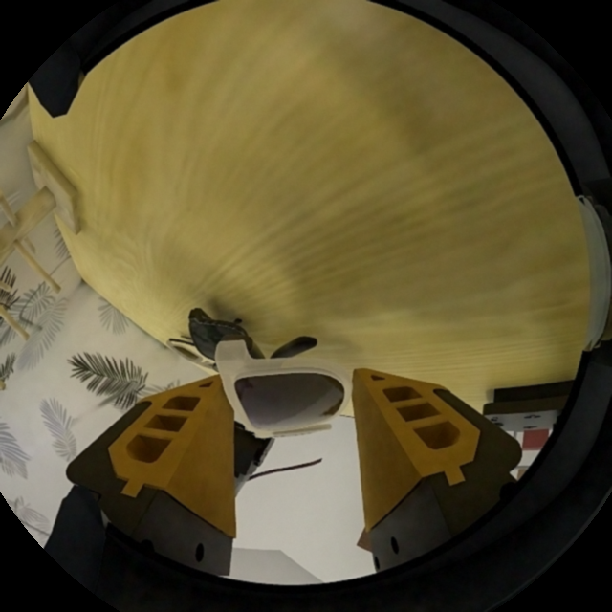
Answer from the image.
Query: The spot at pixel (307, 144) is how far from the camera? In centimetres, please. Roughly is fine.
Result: around 7 cm
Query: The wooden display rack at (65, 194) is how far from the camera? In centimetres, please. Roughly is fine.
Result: around 13 cm
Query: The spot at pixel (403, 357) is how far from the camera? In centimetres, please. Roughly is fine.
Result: around 16 cm
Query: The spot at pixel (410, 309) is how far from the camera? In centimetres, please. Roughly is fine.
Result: around 12 cm
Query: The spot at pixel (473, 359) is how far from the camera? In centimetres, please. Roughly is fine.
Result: around 13 cm
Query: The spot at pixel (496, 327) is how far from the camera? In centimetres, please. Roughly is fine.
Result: around 10 cm
